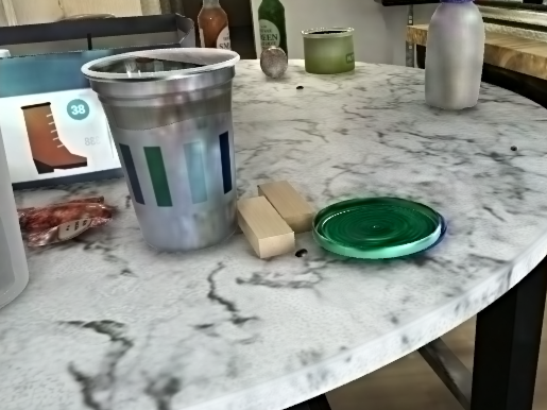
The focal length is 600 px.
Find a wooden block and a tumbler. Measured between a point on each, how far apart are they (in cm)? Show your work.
Wooden block: at (265, 237), depth ≈ 39.8 cm
Tumbler: at (170, 169), depth ≈ 38.3 cm
Difference across the image ≈ 7.3 cm
Depth difference = 39.8 - 38.3 = 1.5 cm
Straight-line distance = √(difference across the image² + depth difference²) = √(7.3² + 1.5²) = 7.5 cm
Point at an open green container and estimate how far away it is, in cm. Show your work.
Position in the image: (337, 41)
Opposite edges: (304, 50), (353, 50)
Span in the image = 353 - 304 = 49 px
Actual span ≈ 8.1 cm
Distance from the camera = focal length · actual span / span in the image = 600 · 8.1 / 49 = 99.2 cm
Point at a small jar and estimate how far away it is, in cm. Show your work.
Position in the image: (274, 66)
Opposite edges: (274, 45), (274, 77)
Span in the image = 77 - 45 = 32 px
Actual span ≈ 4.9 cm
Distance from the camera = focal length · actual span / span in the image = 600 · 4.9 / 32 = 91.9 cm
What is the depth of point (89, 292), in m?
0.375
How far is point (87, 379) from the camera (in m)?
0.297
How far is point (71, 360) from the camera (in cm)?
31.2
